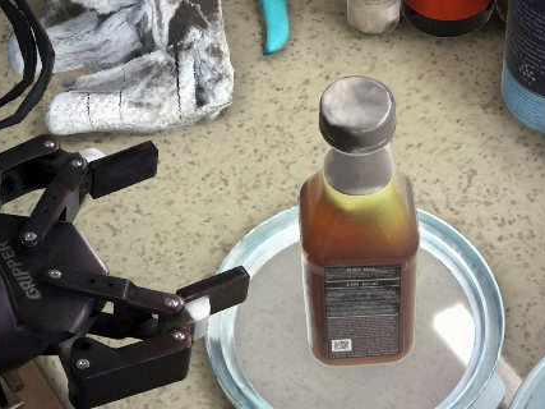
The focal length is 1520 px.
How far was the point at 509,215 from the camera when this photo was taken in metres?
1.012

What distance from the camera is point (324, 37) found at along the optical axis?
111.5 centimetres

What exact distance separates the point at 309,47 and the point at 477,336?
0.272 meters

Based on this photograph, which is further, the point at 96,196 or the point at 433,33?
the point at 433,33

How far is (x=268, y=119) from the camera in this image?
1.071 m

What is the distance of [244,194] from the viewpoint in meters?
1.033

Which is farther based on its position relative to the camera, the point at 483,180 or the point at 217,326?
the point at 483,180

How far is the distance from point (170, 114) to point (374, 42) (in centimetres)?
16.3

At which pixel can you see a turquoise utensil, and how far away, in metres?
[277,15], 1.113 metres

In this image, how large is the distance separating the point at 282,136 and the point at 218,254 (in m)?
0.108

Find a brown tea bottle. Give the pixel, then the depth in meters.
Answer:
(366, 235), 0.840 meters

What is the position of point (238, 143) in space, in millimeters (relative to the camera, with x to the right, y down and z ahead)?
(-24, -42, 1060)

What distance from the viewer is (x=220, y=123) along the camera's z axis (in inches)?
42.19

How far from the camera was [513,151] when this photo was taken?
1043mm

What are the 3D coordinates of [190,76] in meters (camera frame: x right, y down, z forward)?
(-0.057, -0.090, 1.066)

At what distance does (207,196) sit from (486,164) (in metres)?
0.192

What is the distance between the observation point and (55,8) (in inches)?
43.81

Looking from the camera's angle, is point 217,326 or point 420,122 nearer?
point 217,326

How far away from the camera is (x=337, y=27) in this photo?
44.11 inches
